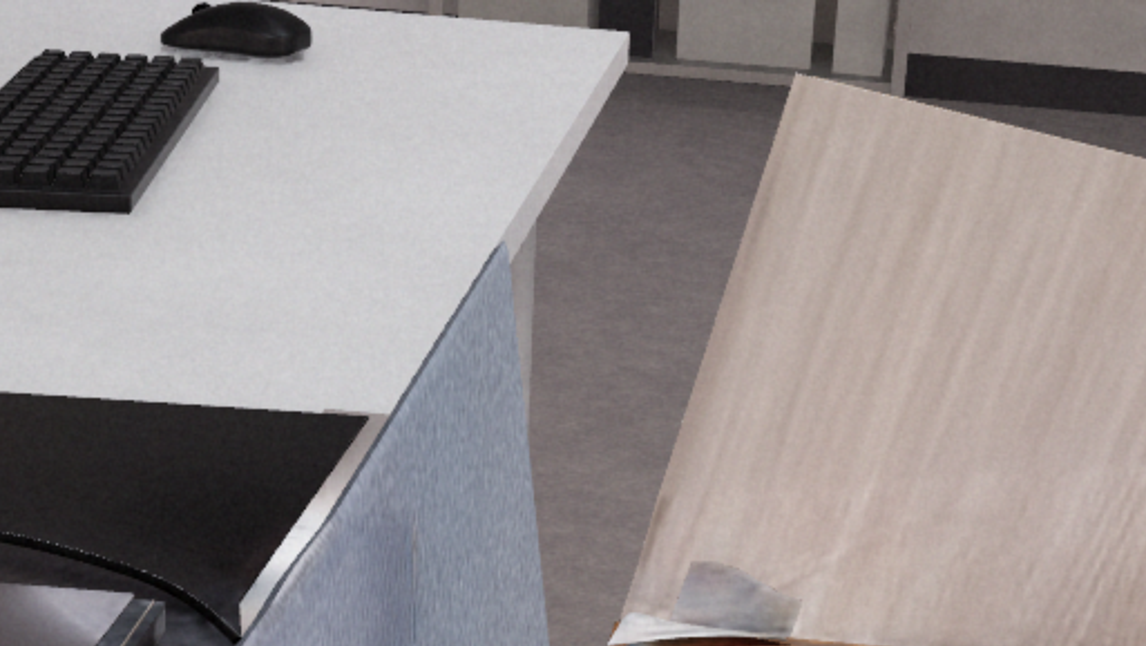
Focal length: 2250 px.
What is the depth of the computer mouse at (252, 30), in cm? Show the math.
Real size: about 10.8 cm
Endpoints: (165, 30), (309, 30)
Size in pixels = 309 - 165 = 144 px
Depth = focal length * real size / size in pixels = 2250 * 10.8 / 144 = 168.8 cm
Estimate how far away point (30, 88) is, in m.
1.49
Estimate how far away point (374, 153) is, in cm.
146.5
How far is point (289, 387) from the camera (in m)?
1.04
